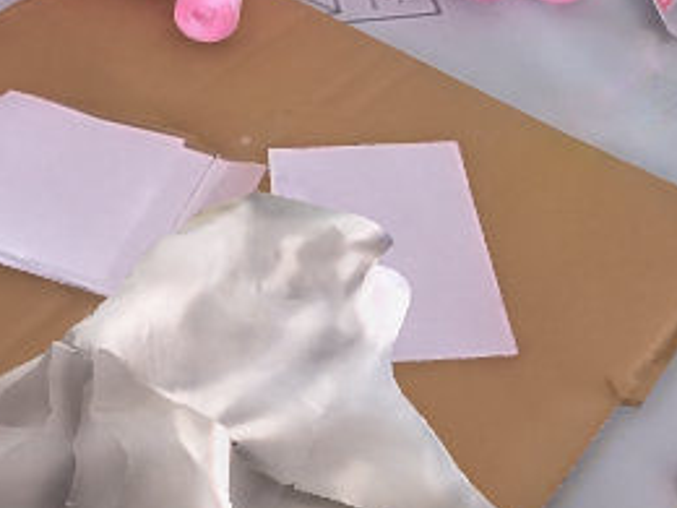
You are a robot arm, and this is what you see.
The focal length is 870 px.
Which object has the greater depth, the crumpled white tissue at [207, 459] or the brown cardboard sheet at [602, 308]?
The brown cardboard sheet, it's more distant.

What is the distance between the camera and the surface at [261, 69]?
0.400 m from the camera.

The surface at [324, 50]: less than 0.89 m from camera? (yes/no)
yes

